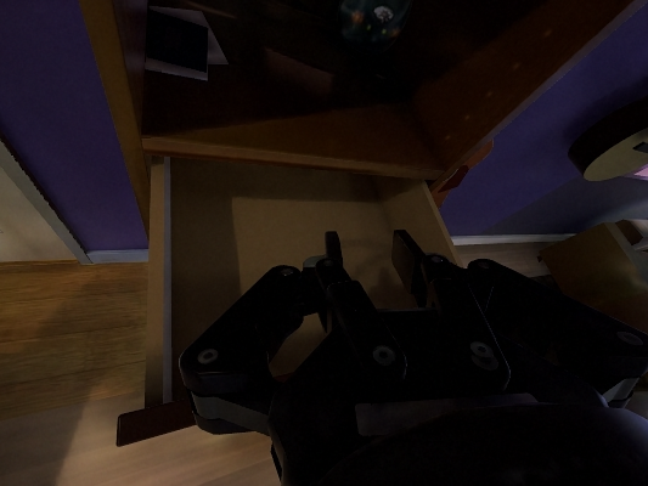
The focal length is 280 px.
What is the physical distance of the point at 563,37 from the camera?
0.822 feet

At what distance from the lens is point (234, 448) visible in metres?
1.035

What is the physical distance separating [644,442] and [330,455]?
0.048 m

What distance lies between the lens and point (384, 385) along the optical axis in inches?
2.69

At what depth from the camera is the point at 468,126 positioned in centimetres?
33.7

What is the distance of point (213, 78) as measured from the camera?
28.6 cm

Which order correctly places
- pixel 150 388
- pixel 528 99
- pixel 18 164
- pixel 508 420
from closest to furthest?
pixel 508 420 → pixel 150 388 → pixel 528 99 → pixel 18 164

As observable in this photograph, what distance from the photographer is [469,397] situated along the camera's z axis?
66mm

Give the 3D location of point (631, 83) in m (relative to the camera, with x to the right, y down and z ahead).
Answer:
(1.003, -0.521, 0.914)

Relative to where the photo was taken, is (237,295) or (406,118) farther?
(406,118)

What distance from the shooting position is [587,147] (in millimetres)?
941

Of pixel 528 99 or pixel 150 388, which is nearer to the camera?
pixel 150 388

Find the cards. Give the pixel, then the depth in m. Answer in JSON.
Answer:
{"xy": [178, 32], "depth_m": 0.291}

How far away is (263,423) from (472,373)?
54 millimetres

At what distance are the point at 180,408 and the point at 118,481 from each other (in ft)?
3.699

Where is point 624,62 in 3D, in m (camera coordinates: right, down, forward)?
(0.883, -0.531, 0.824)

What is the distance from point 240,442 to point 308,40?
4.101 ft

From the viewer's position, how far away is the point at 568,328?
0.281 feet
